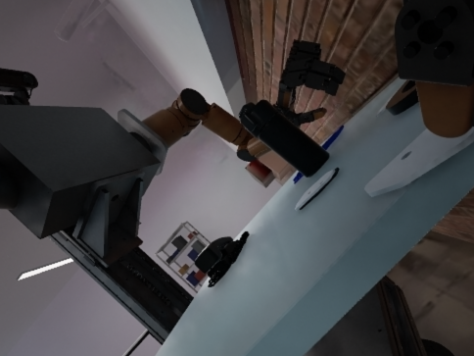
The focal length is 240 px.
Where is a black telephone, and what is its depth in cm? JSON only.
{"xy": [205, 263], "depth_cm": 48.0}
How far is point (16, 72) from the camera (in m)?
0.657
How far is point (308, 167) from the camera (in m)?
0.502
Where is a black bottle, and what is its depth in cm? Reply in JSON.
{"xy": [313, 159], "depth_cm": 49.5}
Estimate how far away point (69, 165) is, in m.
0.536
